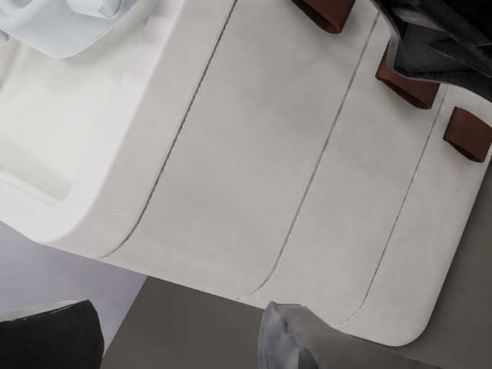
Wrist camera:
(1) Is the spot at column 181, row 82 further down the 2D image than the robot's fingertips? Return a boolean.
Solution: False.
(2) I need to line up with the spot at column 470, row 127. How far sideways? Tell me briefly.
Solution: 14.3cm to the right.
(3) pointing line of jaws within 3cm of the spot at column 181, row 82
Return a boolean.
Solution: true
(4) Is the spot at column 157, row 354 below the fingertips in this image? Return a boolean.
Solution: True.
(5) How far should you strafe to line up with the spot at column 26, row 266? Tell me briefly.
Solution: About 18.6cm to the left, I think.
